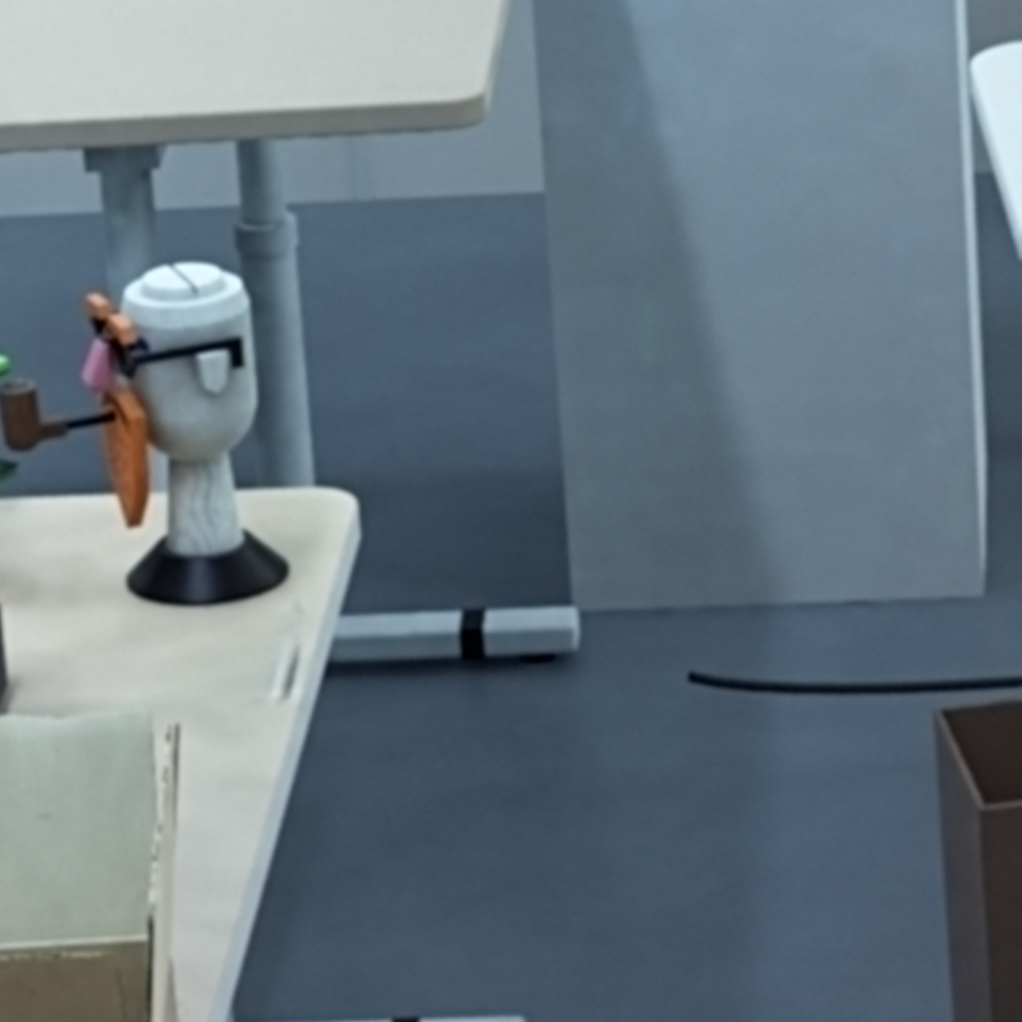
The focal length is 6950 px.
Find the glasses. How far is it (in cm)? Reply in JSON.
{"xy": [113, 322], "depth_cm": 427.9}
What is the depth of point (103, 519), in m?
4.495
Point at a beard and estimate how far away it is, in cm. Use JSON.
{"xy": [133, 442], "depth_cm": 429.7}
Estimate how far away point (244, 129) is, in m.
5.421
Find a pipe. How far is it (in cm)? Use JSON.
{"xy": [23, 417], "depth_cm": 429.4}
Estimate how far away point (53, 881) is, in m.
3.596
